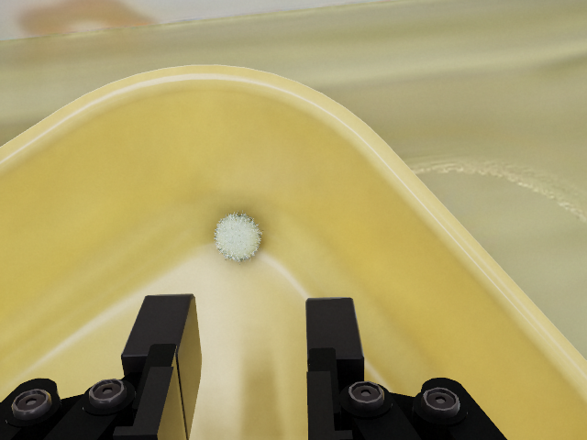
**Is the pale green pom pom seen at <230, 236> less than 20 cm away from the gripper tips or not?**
Yes.

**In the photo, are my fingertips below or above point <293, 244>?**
Below.

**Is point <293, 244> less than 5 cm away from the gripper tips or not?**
No.

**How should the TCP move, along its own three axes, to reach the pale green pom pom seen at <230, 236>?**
1.1 cm left; 2.0 cm down; 7.4 cm forward.

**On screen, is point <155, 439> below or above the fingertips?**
Below.

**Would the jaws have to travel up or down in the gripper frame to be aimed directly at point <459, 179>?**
Down.

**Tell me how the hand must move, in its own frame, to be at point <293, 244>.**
0.7 cm right; 2.6 cm down; 8.0 cm forward.

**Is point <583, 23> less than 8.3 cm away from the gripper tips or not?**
No.

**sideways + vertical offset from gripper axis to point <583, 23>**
10.7 cm right; 2.8 cm up.

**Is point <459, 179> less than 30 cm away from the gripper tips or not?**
Yes.

